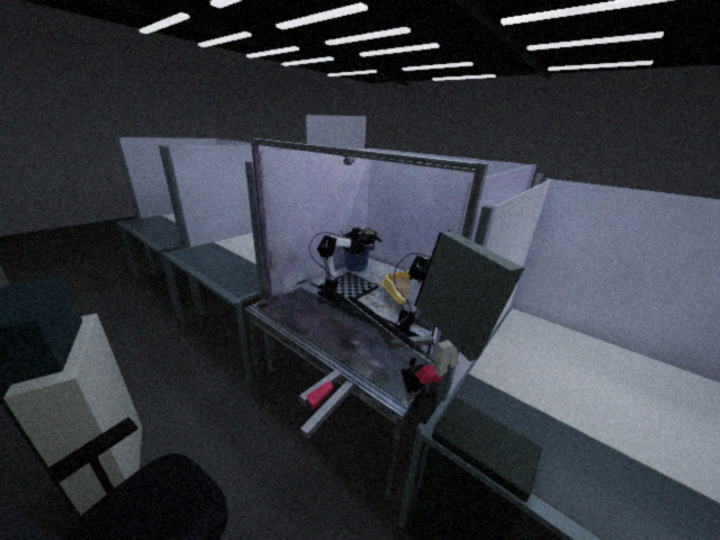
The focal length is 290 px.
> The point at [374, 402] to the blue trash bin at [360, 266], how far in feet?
A straight line from the point at [374, 402] to the blue trash bin at [360, 266] would be 4.1 feet long.
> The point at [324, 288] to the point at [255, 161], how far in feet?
A straight line from the point at [324, 288] to the point at [255, 161] would be 3.1 feet long.
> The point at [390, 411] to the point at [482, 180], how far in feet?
A straight line from the point at [390, 411] to the point at [482, 180] would be 3.3 feet long.
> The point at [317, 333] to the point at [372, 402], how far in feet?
A straight line from the point at [317, 333] to the point at [372, 402] would be 1.7 feet long.
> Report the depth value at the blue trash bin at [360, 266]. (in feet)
Along the camera's viewing axis, the blue trash bin at [360, 266] is 8.0 feet out.
